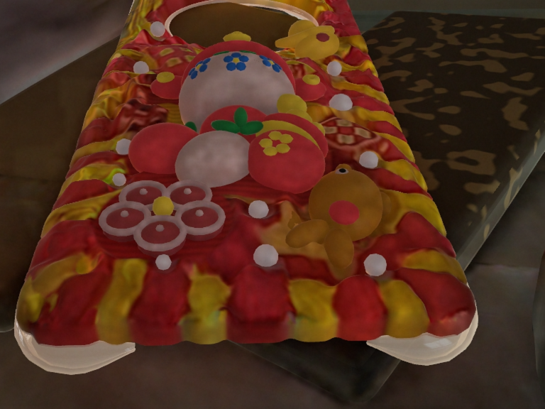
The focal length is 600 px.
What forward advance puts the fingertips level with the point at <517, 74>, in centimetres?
Estimated 9 cm.
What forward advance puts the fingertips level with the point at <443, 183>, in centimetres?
Estimated 4 cm.
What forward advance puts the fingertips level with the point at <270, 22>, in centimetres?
Estimated 13 cm.
